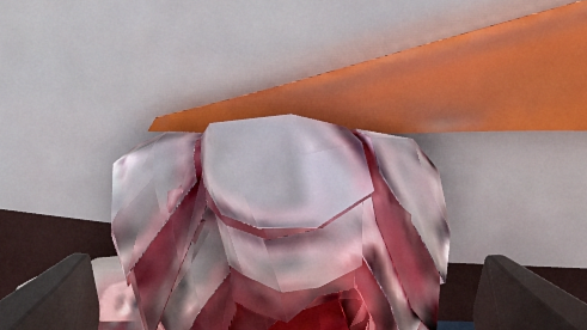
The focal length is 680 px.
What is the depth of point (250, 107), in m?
0.120
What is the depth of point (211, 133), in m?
0.103
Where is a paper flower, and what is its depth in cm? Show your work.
Location: (252, 295)
Edge pixels: (118, 257), (448, 261)
Span in pixels = sqrt((448 - 118)^2 + (261 - 257)^2) = 330 px
Actual span: about 5.2 cm
Depth = focal length * actual span / span in pixels = 680 * 5.2 / 330 = 10.7 cm
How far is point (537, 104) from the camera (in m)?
0.118
